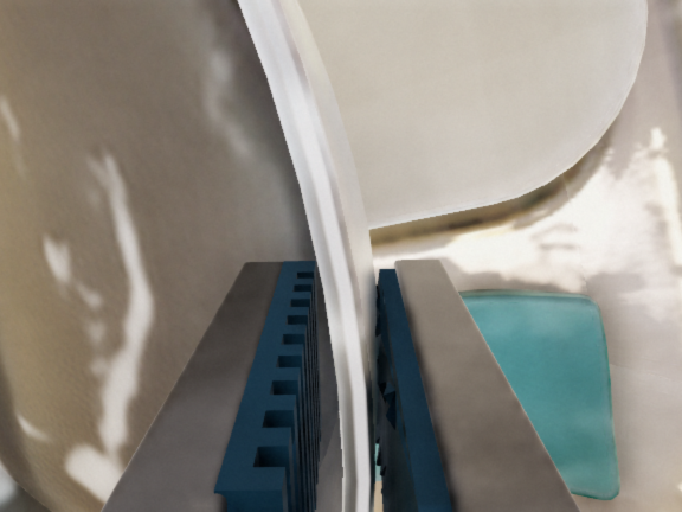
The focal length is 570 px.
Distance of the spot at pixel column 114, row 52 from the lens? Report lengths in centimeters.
9 cm

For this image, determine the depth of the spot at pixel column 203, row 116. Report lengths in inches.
3 in

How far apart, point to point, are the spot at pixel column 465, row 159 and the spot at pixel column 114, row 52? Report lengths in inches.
5 in

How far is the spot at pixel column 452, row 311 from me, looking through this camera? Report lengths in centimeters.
6 cm

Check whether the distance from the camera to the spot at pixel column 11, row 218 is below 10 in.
yes

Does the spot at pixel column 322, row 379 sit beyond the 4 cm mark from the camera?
yes

